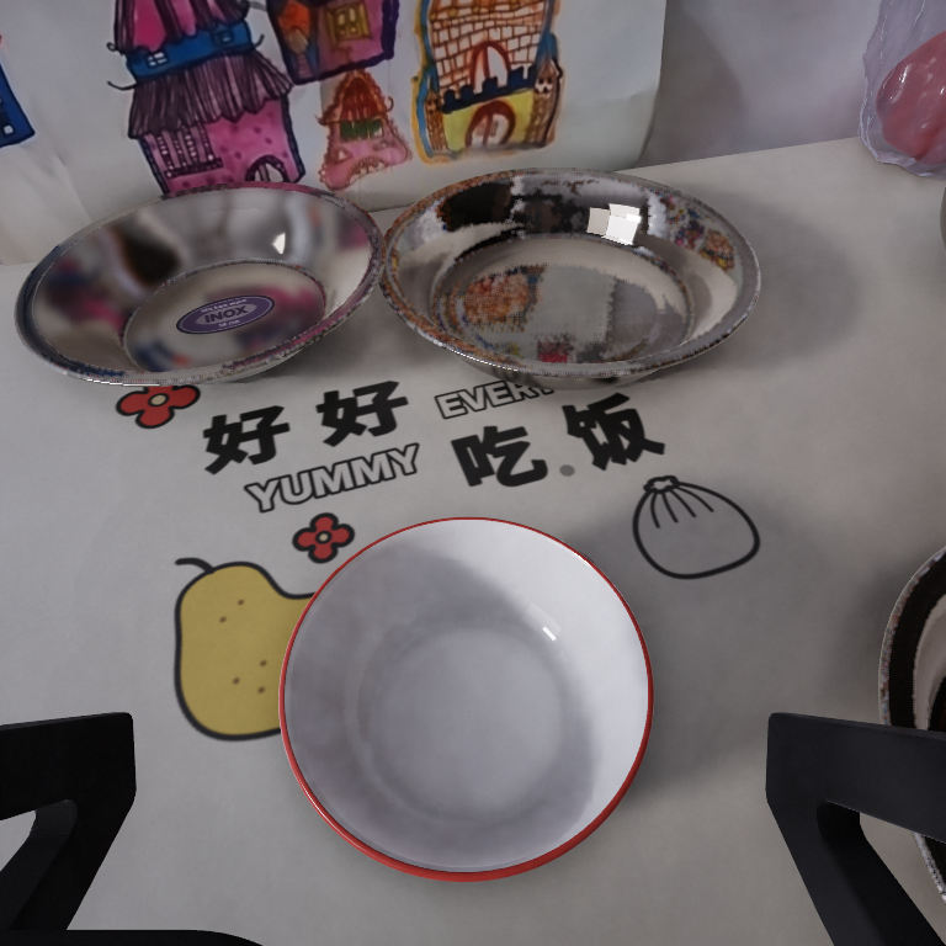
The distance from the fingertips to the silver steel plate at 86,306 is 11 inches.
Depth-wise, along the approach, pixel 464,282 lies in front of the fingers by 9 inches.
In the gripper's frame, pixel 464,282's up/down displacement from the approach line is 5 inches up.
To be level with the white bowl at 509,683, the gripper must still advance 3 inches.
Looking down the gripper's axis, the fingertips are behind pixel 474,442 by 6 inches.
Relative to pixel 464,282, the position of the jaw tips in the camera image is lower.
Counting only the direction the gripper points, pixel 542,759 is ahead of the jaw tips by 2 inches.
